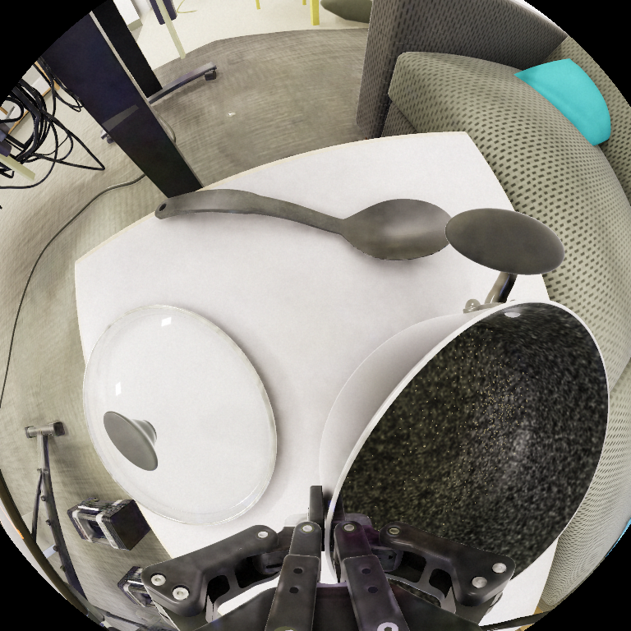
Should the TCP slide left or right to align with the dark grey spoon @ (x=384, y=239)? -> Right
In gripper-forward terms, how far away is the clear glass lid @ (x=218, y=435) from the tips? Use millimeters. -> About 59 millimeters
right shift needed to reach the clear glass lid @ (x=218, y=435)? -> Nope
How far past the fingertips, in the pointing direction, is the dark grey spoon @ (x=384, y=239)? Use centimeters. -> About 8.2 centimeters
